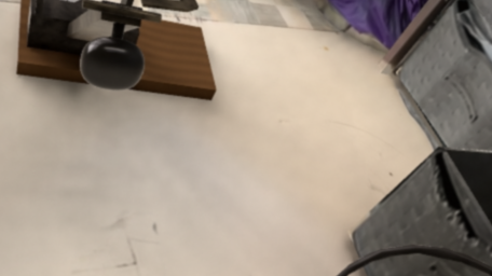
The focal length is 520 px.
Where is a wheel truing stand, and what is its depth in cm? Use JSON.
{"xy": [76, 24], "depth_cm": 58.8}
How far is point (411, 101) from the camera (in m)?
0.989
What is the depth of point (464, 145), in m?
0.876
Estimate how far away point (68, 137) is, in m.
0.638
